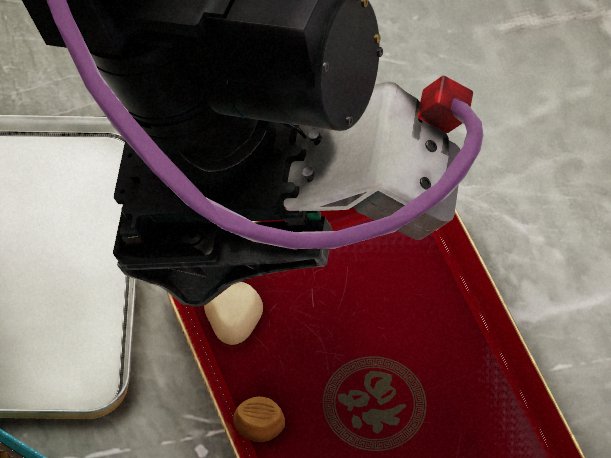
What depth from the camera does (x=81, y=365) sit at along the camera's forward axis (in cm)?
100.8

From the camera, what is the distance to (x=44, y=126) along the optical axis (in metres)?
1.08

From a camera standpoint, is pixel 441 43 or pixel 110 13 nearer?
pixel 110 13

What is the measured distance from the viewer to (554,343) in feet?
3.35

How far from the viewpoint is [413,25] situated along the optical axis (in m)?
1.13

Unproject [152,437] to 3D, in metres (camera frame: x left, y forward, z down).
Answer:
(0.081, 0.989, 0.110)

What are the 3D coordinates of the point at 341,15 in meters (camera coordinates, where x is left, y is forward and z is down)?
(-0.014, 0.740, -0.084)

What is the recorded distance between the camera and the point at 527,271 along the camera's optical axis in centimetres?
104.3

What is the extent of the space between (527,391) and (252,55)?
33.5cm

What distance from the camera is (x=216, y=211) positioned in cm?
70.3

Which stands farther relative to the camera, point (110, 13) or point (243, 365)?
point (243, 365)

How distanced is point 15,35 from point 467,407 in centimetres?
35.6

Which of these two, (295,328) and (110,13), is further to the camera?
(295,328)

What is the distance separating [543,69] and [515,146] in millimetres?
58

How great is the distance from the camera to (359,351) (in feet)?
3.32

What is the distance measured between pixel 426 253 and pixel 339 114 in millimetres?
301

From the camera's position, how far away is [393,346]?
1015 millimetres
